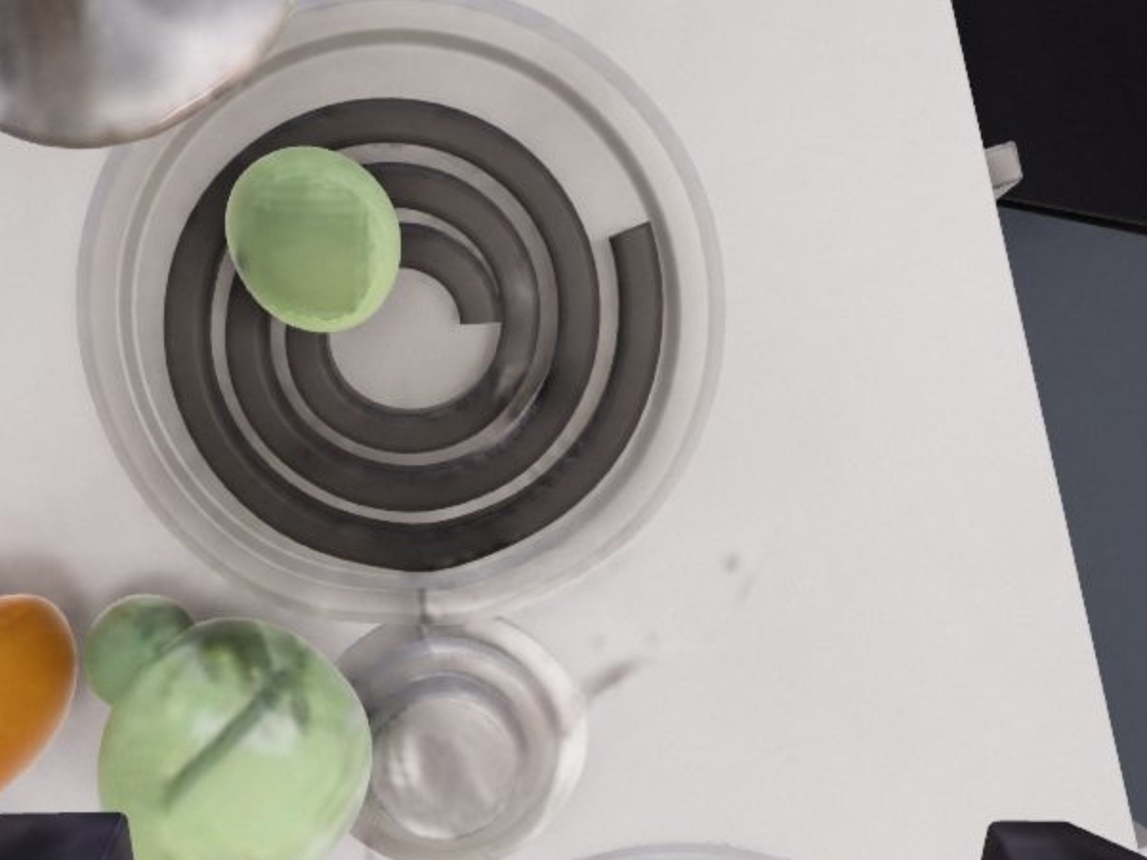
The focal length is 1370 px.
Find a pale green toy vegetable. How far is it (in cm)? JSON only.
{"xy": [203, 763], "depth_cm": 24.5}
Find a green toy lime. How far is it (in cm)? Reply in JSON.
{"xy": [287, 227], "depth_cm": 22.9}
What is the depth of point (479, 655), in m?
0.287
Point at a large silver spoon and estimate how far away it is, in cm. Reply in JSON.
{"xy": [115, 18], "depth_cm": 10.4}
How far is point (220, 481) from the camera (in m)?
0.274
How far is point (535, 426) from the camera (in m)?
0.268
